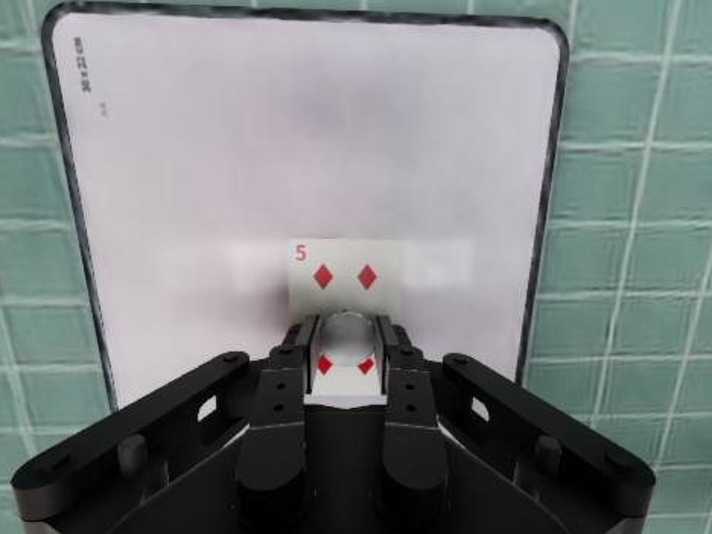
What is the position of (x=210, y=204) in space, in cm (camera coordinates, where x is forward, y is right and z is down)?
(14.6, -6.9, -3.0)

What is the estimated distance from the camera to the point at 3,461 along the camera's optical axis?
0.178 m

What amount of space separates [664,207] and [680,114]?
4.4 cm

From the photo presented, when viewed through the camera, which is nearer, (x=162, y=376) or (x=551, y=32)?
(x=551, y=32)

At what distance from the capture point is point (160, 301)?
0.155 metres

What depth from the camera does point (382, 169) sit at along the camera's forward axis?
0.474 feet

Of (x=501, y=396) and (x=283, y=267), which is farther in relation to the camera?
(x=283, y=267)

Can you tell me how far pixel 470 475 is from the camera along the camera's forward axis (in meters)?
0.063

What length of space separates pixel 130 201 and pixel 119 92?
0.154 feet

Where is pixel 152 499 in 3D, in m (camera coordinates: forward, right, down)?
(0.057, -0.038, 0.044)

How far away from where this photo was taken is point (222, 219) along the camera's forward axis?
14.7 cm

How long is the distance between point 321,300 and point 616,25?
0.187 m

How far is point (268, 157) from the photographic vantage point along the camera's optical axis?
142 millimetres

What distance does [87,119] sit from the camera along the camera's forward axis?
137 millimetres

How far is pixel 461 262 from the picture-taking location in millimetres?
155

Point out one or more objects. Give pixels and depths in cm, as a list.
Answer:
- whiteboard [405,102]: 13.9 cm
- round white disc [349,327]: 14.8 cm

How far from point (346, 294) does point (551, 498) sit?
0.108 metres

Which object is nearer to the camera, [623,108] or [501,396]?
[501,396]
